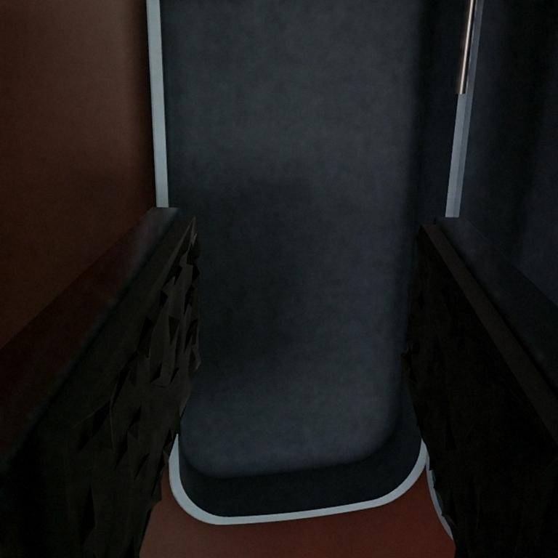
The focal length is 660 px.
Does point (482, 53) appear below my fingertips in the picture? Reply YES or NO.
NO
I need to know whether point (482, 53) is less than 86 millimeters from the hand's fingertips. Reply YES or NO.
YES
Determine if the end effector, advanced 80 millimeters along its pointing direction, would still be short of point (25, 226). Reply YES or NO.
NO
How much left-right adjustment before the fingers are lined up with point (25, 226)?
60 millimeters left
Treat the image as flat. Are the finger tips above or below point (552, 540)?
above
